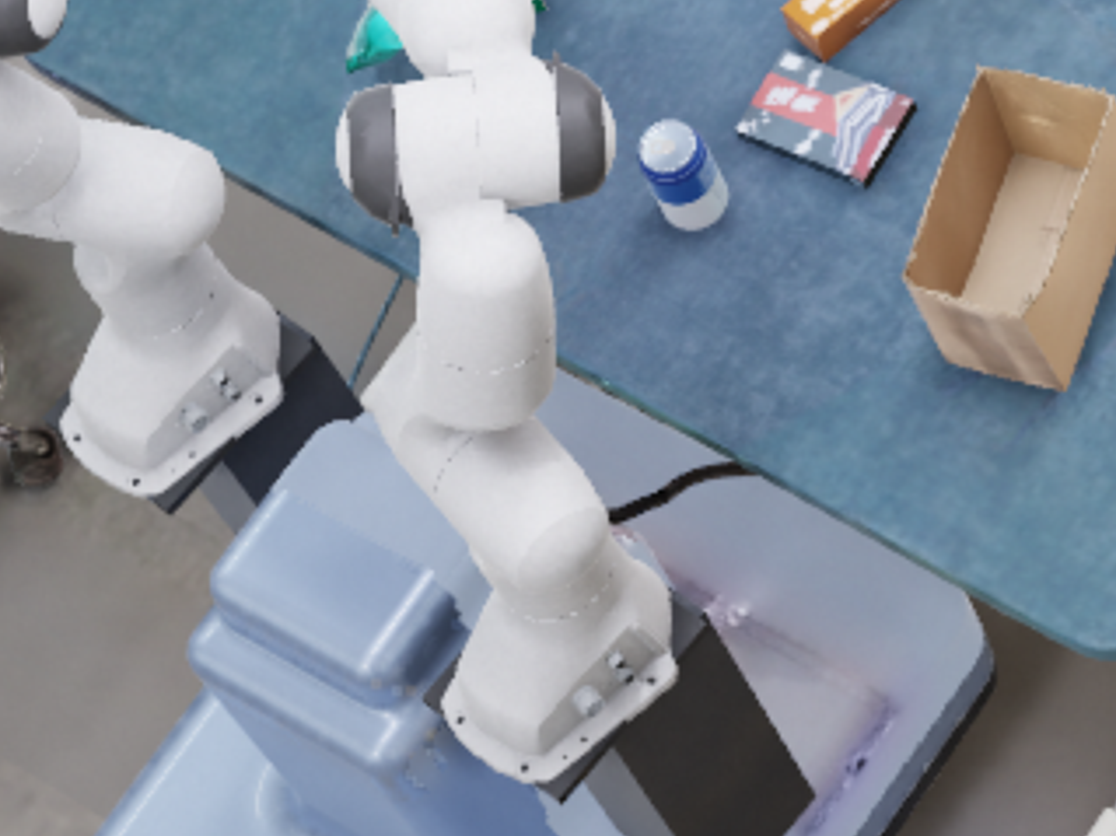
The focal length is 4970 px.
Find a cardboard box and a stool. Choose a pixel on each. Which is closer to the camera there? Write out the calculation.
Cardboard box: pixel (1009, 232), depth ≈ 457.7 cm
Stool: pixel (40, 449), depth ≈ 545.0 cm
Depths: 457.7 < 545.0
Answer: cardboard box
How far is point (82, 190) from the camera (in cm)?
430.8
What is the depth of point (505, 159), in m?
3.929
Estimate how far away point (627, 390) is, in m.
4.563
